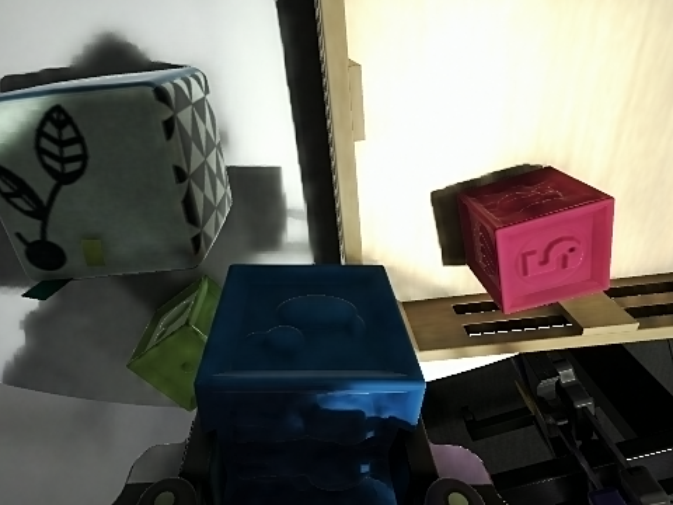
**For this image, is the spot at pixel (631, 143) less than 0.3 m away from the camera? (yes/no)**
yes

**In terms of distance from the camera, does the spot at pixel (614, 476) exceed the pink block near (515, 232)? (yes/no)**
yes

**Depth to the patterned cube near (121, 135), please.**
0.136 m

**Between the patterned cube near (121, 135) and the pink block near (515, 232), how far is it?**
0.179 m

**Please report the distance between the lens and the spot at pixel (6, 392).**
0.553 m

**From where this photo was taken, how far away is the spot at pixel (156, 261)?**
0.163 m

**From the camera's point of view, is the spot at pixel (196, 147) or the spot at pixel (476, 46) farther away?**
the spot at pixel (476, 46)

